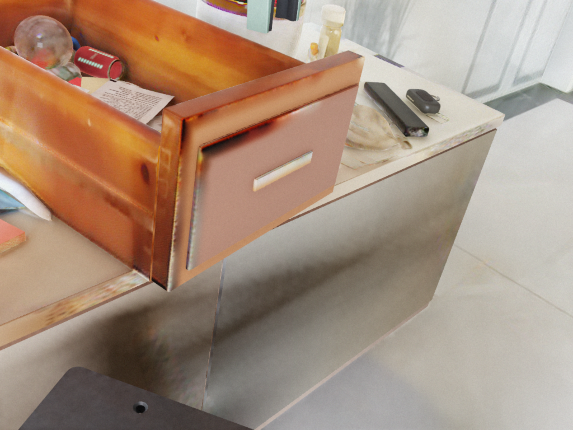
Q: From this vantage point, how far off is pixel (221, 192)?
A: roughly 18.8 in
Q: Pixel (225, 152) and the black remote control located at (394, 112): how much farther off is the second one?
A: roughly 15.3 in
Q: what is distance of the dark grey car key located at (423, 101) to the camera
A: roughly 35.3 in
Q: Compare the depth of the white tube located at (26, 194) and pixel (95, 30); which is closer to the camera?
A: the white tube located at (26, 194)
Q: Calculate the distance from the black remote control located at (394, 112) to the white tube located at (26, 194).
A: roughly 19.4 in
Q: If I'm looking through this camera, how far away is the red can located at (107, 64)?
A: roughly 29.0 in
